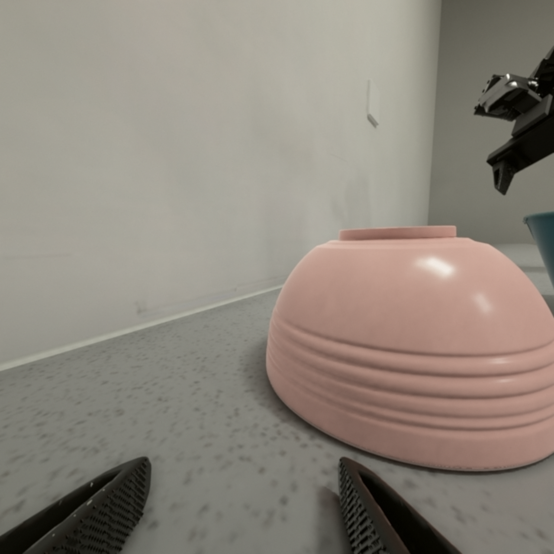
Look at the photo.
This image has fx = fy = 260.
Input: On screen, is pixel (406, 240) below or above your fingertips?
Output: Above
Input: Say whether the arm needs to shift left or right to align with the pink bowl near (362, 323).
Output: right
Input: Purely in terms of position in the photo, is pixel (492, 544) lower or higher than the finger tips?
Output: Lower
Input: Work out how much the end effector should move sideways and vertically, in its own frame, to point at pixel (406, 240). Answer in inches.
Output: 2.6 to the right and 3.2 up
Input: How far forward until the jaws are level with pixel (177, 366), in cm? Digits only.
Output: 8.1
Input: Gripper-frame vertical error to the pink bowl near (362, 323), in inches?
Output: 1.8 up
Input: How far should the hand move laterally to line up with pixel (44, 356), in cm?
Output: 15.1 to the left
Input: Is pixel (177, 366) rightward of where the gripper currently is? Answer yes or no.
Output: No
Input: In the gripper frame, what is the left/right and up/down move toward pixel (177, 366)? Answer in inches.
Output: 2.1 to the left and 0.6 up
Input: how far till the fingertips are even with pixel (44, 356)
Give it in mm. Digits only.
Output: 99
